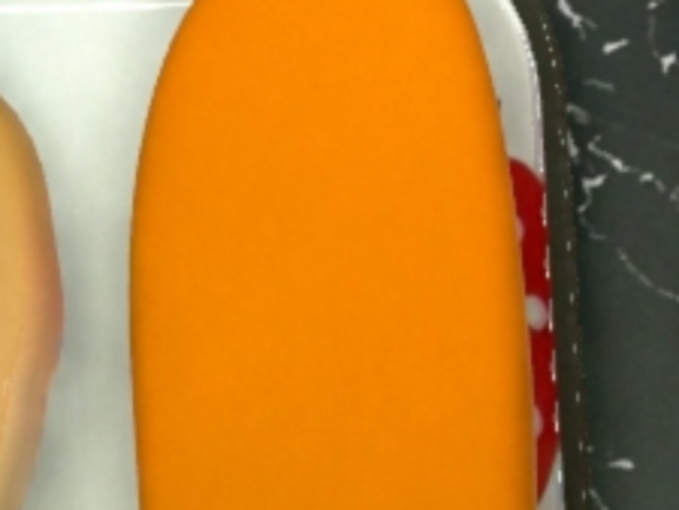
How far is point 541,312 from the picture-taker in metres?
1.107

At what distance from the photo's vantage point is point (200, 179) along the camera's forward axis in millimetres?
1082

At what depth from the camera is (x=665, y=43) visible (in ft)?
3.734

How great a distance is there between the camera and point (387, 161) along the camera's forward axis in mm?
1080

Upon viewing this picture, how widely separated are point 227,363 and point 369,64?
6.1cm

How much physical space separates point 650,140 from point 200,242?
0.102 m

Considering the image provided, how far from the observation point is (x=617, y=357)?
1.122 meters

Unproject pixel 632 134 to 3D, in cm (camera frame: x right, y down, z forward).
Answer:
(5.6, -2.3, 113.3)

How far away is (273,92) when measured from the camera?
1086 millimetres

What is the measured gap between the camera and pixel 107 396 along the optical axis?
3.649 ft

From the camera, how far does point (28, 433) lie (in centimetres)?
107.8

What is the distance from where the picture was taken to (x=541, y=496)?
1.101 m

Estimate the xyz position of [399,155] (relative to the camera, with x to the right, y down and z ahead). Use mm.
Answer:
(11, -18, 1080)

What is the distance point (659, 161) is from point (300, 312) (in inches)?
3.69

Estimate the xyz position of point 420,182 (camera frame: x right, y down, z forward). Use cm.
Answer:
(1.5, -1.3, 107.8)

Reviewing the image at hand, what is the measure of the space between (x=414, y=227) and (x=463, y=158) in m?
0.016

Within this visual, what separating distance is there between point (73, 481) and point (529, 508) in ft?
0.303
